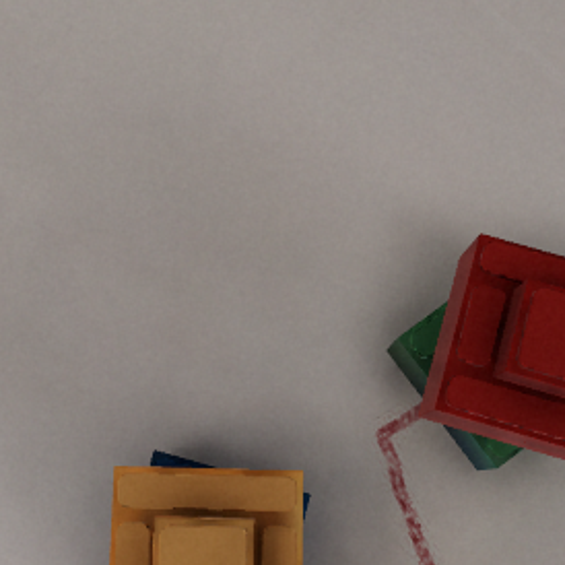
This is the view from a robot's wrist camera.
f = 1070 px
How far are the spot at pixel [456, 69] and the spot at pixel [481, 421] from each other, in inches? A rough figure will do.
4
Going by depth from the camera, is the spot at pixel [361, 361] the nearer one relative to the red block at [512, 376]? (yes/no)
No.
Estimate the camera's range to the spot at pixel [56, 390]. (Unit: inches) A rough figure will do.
9
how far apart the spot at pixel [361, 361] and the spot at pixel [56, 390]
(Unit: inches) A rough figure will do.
3
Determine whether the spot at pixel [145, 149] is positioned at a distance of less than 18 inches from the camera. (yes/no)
Yes.
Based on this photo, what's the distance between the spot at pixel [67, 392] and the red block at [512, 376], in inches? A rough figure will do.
4
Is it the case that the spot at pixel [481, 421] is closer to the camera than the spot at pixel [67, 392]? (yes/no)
Yes.
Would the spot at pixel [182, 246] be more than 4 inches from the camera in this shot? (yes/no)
Yes.
